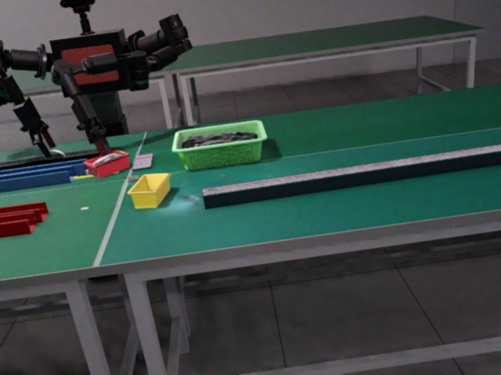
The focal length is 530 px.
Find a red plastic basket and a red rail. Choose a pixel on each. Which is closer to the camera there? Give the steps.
Red plastic basket: pixel (120, 163), depth ≈ 195.7 cm
Red rail: pixel (15, 225), depth ≈ 153.0 cm
Comparison: 153.0 < 195.7
Answer: red rail
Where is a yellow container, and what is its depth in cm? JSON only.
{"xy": [142, 197], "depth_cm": 160.1}
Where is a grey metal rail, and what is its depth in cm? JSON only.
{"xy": [304, 182], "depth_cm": 155.3}
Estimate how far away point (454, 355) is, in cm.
169.7
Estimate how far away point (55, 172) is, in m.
1.948
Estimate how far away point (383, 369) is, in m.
1.888
